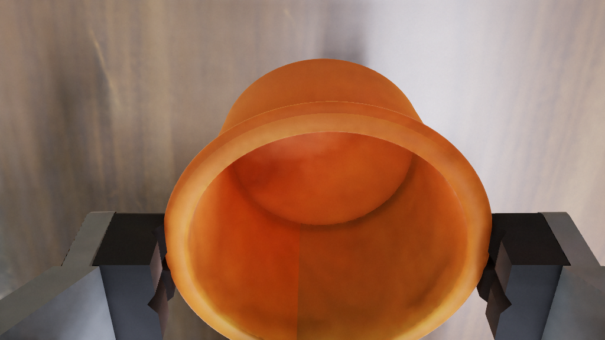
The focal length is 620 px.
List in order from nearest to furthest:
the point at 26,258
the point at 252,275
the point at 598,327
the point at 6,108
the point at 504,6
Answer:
the point at 598,327
the point at 252,275
the point at 504,6
the point at 6,108
the point at 26,258

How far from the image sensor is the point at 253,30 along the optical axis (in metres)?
0.23

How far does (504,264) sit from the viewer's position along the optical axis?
106 mm

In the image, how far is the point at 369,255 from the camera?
0.480 feet

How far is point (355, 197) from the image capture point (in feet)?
0.50

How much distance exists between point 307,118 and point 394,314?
0.05 m

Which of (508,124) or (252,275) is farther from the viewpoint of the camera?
(508,124)

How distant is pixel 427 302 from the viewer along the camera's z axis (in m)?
0.13

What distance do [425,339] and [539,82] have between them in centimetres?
14.3

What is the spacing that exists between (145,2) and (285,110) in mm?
140

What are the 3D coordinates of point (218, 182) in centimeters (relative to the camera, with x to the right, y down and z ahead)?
(-1.9, 0.3, 13.8)

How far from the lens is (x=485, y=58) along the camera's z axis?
0.760ft

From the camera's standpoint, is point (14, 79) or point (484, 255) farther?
point (14, 79)

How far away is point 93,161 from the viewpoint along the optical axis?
25.6 centimetres

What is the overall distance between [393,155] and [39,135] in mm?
163

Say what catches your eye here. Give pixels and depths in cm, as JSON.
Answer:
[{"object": "orange stacking cup", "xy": [347, 166], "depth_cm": 14.8}]

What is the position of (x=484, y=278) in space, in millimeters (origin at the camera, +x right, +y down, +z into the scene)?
(34, 20, 118)

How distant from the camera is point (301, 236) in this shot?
15.5 centimetres
